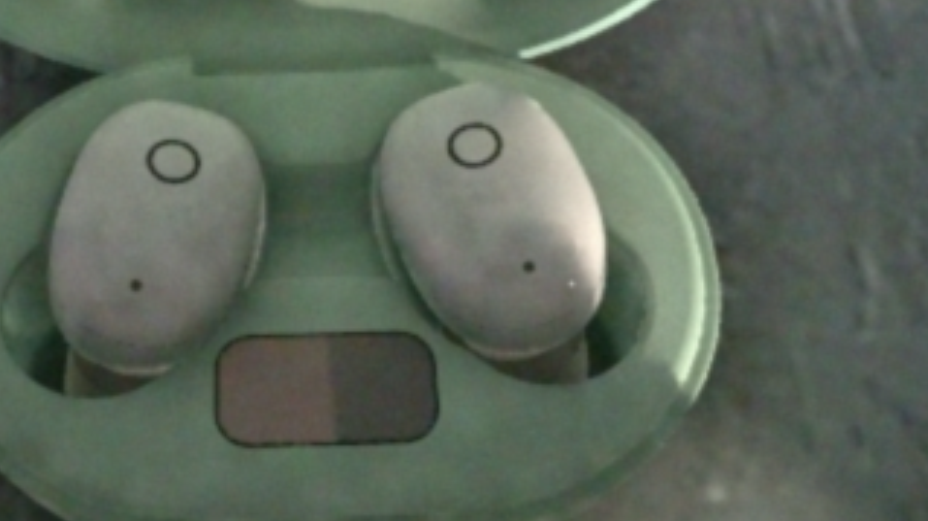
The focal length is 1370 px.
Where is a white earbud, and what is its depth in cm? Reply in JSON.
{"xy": [135, 211], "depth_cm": 9.8}
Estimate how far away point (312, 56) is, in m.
0.116
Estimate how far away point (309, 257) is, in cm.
10.4
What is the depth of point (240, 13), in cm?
11.7
